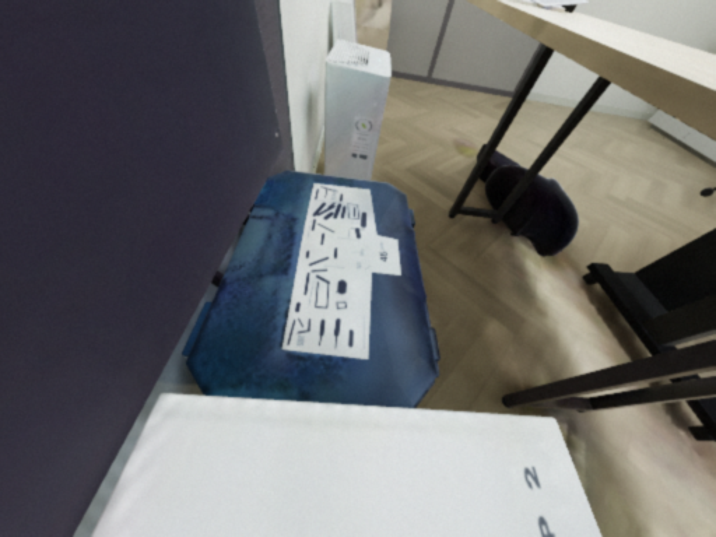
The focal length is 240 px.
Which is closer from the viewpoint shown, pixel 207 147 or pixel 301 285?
pixel 207 147

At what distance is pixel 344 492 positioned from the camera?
129 millimetres

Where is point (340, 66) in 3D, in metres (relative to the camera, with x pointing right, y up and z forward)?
(-0.056, 0.648, 0.757)

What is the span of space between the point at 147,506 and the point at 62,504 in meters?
0.032

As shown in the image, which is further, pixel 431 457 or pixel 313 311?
pixel 313 311

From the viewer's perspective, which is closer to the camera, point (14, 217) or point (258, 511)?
point (14, 217)

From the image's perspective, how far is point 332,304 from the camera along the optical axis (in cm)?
27.9

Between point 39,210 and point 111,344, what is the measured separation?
6.8 centimetres

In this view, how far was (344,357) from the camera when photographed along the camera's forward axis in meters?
0.245

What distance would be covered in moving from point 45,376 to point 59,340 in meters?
0.014

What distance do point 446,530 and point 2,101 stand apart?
258 mm

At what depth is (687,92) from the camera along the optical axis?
267 mm

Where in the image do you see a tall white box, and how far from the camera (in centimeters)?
(344, 91), 81.0 centimeters

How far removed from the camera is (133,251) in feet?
0.416

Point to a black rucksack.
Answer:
[554, 214]

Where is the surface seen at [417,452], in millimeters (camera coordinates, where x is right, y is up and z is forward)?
(36, -112, 144)

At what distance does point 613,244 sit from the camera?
1.213m

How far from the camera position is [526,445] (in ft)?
0.503

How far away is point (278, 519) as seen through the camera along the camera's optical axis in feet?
0.393
